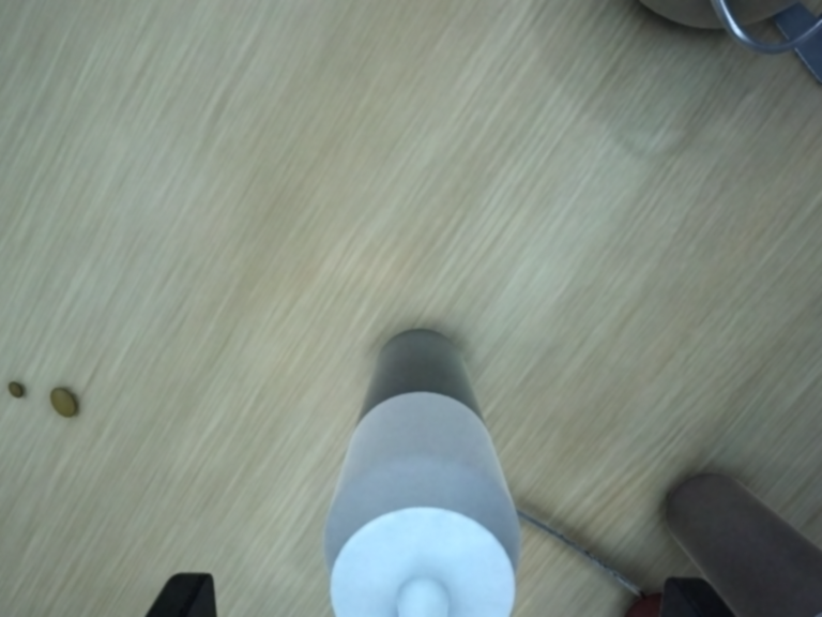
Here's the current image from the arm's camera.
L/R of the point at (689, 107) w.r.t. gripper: Right
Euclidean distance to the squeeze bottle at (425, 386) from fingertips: 0.058 m
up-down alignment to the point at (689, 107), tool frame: 0.128 m up
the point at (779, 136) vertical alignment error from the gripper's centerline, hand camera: 0.115 m up
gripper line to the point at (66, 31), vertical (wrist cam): 0.161 m up
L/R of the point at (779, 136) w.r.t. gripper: Right
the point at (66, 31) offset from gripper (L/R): 0.166 m to the left
